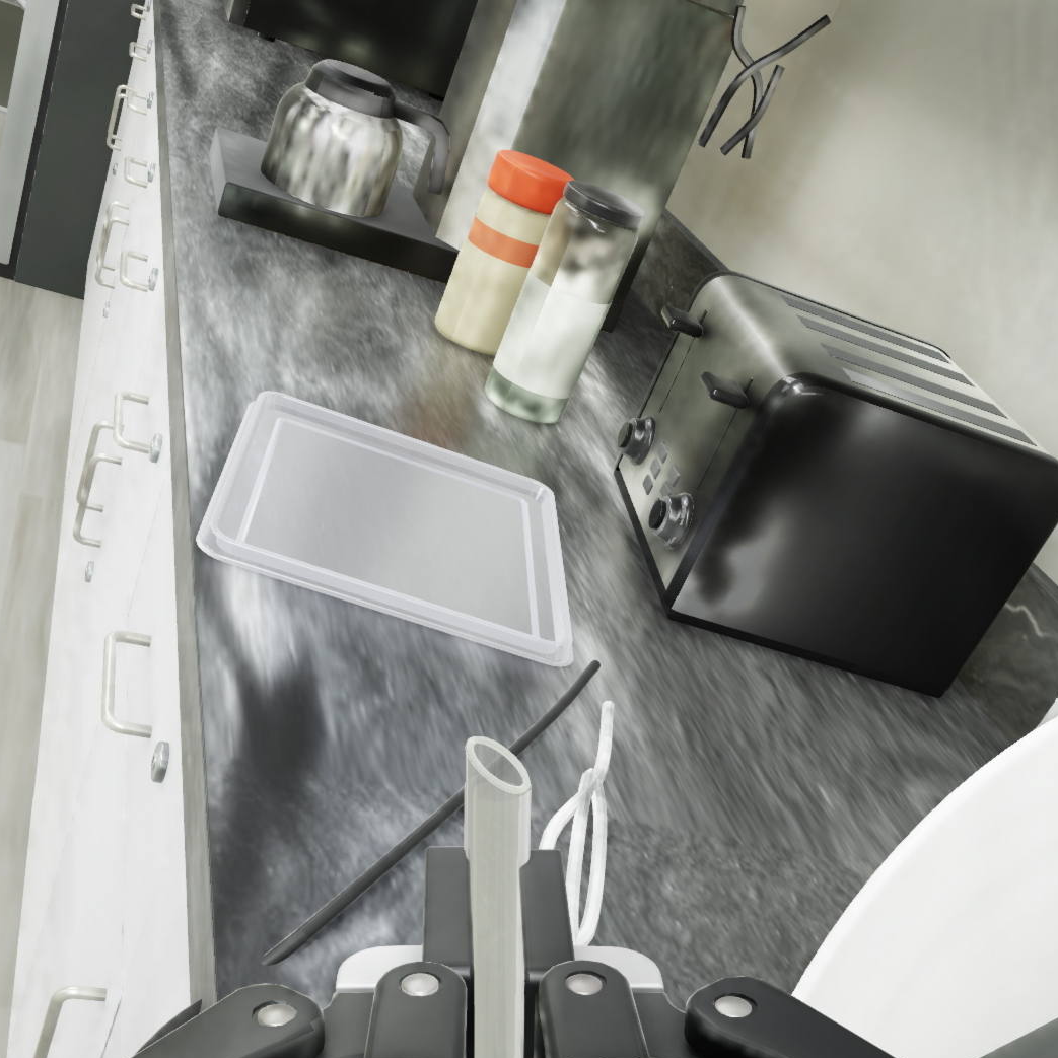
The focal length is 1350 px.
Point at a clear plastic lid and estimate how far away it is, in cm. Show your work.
Location: (336, 524)
Edges: (223, 467), (564, 581)
Size in the image = √((564 − 223)² + (581 − 467)²) = 360 px
True size ≈ 23.8 cm
Depth = focal length × true size / size in the image = 1350 × 23.8 / 360 = 89.2 cm
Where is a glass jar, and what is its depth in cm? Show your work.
Location: (585, 222)
Edges: (518, 416), (609, 190)
Size in the image = √((609 − 518)² + (416 − 190)²) = 244 px
True size ≈ 19.8 cm
Depth = focal length × true size / size in the image = 1350 × 19.8 / 244 = 109.5 cm
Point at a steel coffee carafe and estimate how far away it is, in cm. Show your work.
Location: (336, 149)
Edges: (275, 115), (445, 172)
Size in the image = √((445 − 275)² + (172 − 115)²) = 179 px
True size ≈ 18.2 cm
Depth = focal length × true size / size in the image = 1350 × 18.2 / 179 = 137.3 cm
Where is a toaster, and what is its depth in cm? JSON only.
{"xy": [867, 428], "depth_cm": 86.1}
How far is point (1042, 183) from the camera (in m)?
1.074
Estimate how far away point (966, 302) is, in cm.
113.3
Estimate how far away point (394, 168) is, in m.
1.395
